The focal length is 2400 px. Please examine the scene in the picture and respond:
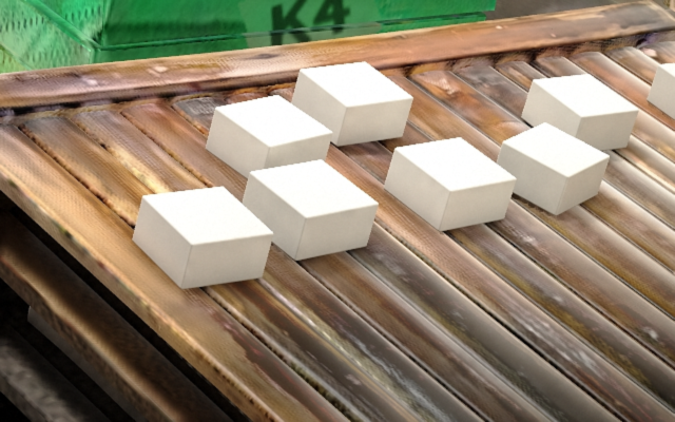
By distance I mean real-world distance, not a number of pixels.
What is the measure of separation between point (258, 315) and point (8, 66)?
1205mm

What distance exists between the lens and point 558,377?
45.89 inches

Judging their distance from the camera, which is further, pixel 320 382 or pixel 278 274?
pixel 278 274

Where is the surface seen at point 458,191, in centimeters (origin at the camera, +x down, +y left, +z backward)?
(-1.0, -6.3, -126.0)

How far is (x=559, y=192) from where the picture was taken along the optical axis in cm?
131.2

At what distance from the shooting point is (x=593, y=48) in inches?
60.71

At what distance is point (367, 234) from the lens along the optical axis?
122.8 centimetres

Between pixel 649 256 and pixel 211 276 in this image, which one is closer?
pixel 211 276

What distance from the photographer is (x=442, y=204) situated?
4.140 feet

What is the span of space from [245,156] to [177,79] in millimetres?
96

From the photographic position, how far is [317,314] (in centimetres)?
116.1

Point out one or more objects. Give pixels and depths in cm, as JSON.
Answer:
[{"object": "white block", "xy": [448, 174], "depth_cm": 127.1}]

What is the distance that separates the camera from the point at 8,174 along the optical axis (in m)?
1.211

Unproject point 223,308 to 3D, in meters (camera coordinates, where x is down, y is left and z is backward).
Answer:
(0.047, 0.055, -1.152)

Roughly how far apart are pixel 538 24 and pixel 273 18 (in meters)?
0.785

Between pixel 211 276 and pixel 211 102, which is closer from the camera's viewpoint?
pixel 211 276

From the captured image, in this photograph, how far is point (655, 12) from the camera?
159.8cm

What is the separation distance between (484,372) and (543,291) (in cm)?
10.1
